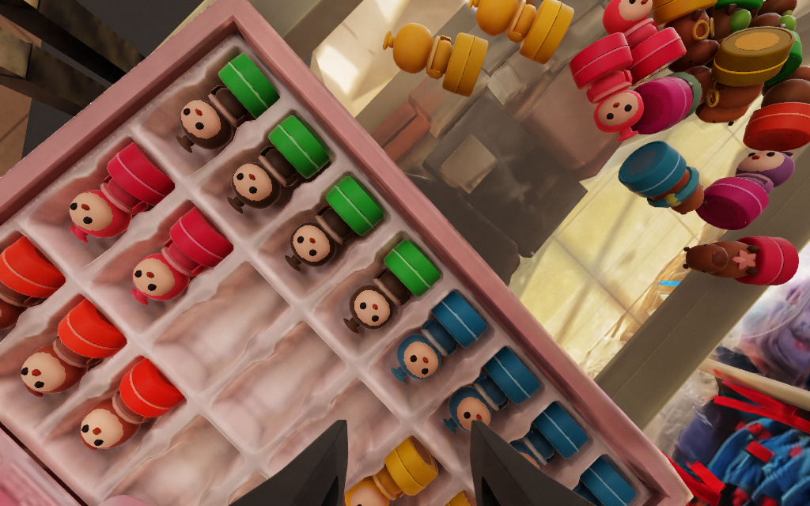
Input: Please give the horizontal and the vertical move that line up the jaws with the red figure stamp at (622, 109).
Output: right 91 mm and up 106 mm
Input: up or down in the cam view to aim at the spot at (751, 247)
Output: up
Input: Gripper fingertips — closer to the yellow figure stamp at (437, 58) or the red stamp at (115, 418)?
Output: the red stamp
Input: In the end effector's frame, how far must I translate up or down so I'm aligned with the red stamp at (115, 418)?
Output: down 11 mm
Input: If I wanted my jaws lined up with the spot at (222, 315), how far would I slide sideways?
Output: left 80 mm
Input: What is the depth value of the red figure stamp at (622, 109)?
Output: approximately 142 mm
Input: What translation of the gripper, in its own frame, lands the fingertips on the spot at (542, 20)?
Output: right 55 mm, up 140 mm and forward 65 mm
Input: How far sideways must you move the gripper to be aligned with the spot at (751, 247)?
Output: right 152 mm
